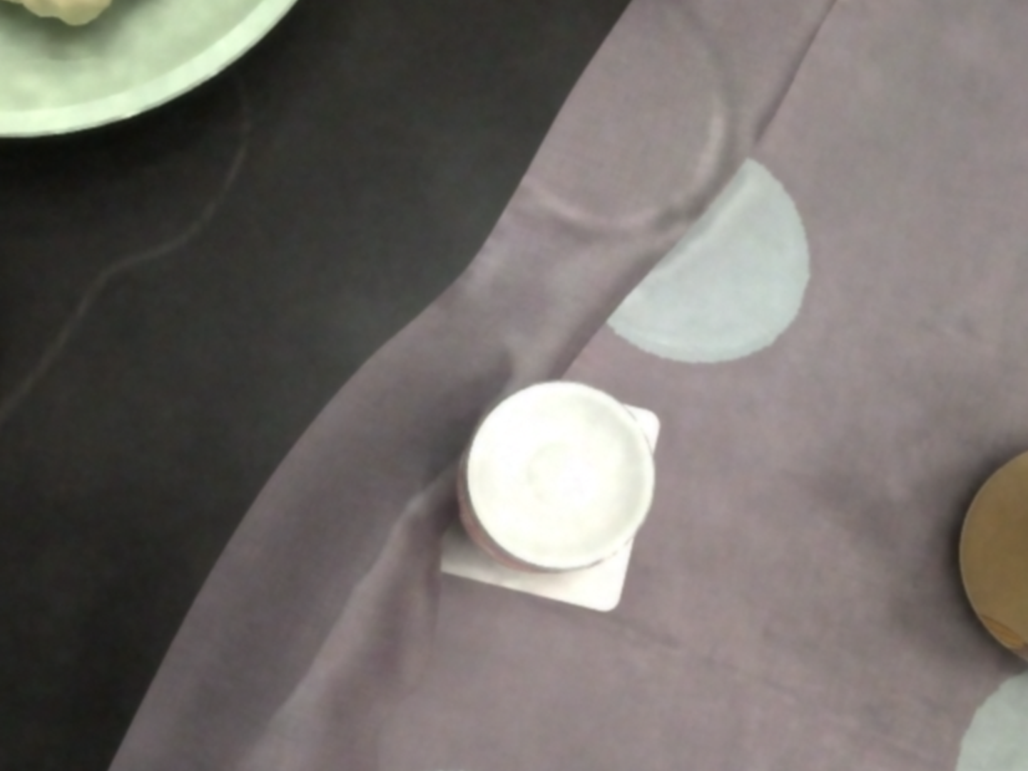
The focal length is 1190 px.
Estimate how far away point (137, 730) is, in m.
0.352
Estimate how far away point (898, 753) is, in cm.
35.6
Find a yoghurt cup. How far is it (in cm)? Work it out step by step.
Position in the image: (527, 495)
Opposite edges: (460, 464), (648, 511)
Span in pixels = sqrt((648 - 460)^2 + (511 - 464)^2) = 194 px
Physical span ≈ 4.8 cm
Depth = focal length * physical span / span in pixels = 1190 * 4.8 / 194 = 29.4 cm
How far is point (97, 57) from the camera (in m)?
0.354
